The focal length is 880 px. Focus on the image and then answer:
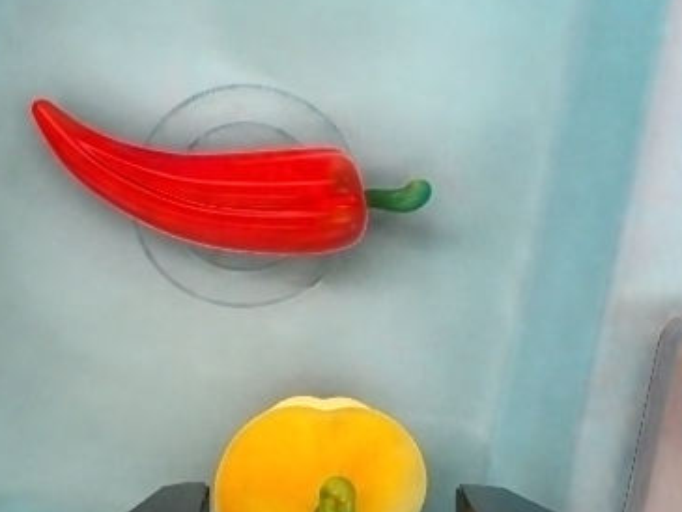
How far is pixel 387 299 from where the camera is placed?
0.244m

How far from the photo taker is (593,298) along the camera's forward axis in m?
0.196

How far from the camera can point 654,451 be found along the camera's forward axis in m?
0.182

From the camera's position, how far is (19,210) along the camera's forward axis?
237 millimetres

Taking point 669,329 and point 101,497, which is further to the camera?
point 101,497

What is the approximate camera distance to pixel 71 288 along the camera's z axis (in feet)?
0.782

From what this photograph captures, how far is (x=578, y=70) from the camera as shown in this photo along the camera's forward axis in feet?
0.782

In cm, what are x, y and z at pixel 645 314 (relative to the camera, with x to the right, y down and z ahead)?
(6.5, 1.3, 18.9)

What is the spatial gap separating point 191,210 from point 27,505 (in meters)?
0.094

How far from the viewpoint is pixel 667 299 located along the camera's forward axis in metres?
0.190

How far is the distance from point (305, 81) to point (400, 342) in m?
0.077

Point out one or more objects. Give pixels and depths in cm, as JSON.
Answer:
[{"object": "red chili pepper", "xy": [318, 215], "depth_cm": 21.7}, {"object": "yellow bell pepper", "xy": [333, 458], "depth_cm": 19.7}]

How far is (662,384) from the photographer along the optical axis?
0.604 feet

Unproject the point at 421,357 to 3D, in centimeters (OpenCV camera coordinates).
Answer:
(2.2, 2.8, 24.5)

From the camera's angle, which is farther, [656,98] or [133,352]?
[133,352]

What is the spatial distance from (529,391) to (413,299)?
4.1 centimetres
